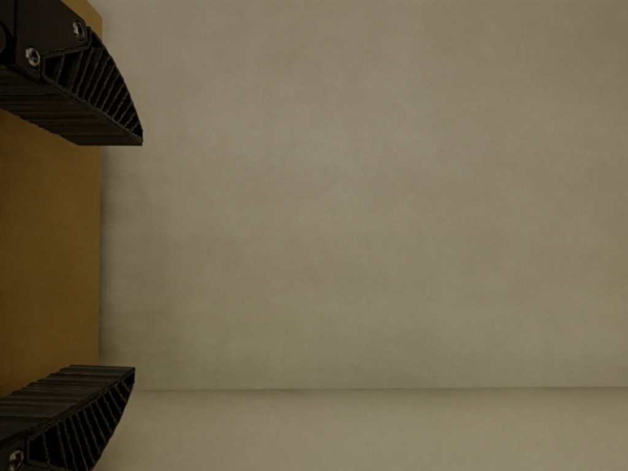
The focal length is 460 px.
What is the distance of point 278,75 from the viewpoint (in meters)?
0.271

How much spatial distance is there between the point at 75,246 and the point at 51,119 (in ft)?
0.281

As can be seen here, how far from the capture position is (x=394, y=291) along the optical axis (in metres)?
0.273

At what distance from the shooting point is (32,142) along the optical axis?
182 mm

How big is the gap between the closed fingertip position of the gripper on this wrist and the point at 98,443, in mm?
72

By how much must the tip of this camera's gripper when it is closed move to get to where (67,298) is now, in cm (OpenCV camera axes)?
(-3.4, 2.1, 2.2)

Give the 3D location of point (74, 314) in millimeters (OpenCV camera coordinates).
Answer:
(-113, 37, 218)

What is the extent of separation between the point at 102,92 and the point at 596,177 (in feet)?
0.896

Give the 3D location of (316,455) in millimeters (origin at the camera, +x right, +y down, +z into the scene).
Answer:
(1, 89, 185)

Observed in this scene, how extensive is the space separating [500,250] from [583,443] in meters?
0.112

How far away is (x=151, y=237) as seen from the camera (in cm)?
26.6

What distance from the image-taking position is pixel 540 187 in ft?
0.910

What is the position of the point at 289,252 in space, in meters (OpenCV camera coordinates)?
(-0.014, 0.010, 0.270)

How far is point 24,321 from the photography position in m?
0.177

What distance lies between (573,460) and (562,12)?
250mm

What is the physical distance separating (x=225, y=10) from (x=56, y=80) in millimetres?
173

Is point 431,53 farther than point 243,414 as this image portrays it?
Yes

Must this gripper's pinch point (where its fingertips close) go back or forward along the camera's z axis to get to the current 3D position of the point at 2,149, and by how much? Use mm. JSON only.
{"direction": "back", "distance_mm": 25}

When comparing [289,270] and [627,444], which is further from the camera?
[289,270]

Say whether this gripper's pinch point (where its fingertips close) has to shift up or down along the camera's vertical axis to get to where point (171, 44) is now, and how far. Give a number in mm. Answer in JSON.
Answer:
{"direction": "up", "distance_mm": 119}

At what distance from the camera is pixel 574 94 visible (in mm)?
279

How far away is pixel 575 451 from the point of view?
19.0 centimetres

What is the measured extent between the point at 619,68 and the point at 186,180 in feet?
0.889

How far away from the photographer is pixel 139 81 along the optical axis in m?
0.267
